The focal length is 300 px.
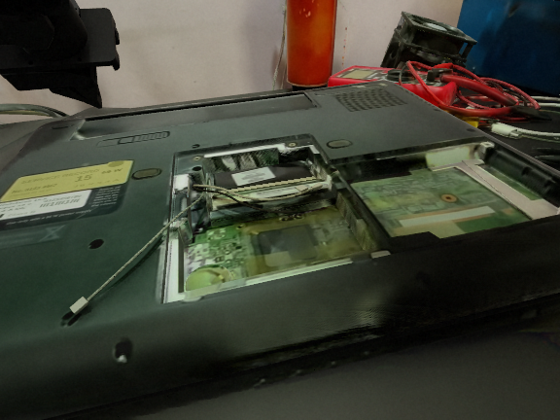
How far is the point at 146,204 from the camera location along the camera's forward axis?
162 mm

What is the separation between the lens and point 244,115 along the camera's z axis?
26.0 centimetres

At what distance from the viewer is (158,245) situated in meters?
0.14

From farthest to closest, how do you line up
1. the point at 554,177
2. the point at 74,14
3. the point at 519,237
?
1. the point at 74,14
2. the point at 554,177
3. the point at 519,237

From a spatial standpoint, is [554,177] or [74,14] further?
[74,14]

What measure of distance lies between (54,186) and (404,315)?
20.3 centimetres

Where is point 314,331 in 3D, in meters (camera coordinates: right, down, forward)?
(0.013, 0.046, 0.113)

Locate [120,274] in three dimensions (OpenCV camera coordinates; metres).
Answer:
(-0.067, 0.027, 0.125)

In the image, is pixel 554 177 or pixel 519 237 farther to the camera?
pixel 554 177

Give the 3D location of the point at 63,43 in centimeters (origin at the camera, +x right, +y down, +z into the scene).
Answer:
(-19.0, -14.6, 26.2)

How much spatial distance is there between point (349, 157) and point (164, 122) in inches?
6.33

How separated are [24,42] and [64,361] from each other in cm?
27.0

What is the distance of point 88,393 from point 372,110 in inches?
9.86

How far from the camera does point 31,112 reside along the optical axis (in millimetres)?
410

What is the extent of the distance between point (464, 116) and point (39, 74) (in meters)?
0.41

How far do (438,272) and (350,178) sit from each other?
0.09 m

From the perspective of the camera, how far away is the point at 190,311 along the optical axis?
0.366 feet

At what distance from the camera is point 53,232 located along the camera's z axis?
0.15m

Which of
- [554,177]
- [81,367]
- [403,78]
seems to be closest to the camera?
[81,367]

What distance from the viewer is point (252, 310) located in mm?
112

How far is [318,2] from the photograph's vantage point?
0.35 meters

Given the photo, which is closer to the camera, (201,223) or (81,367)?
(81,367)

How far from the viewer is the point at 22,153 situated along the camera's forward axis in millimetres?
222
